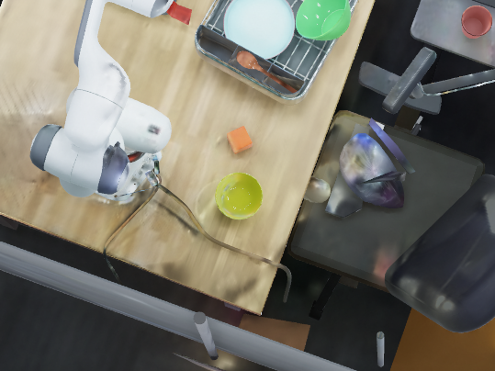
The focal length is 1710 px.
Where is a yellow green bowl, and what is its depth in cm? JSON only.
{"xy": [232, 197], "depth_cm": 438.8}
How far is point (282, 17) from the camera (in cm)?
440.1
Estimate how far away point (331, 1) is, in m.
4.390
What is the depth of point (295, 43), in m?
4.441
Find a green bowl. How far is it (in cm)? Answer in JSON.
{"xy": [329, 16], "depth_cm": 440.3}
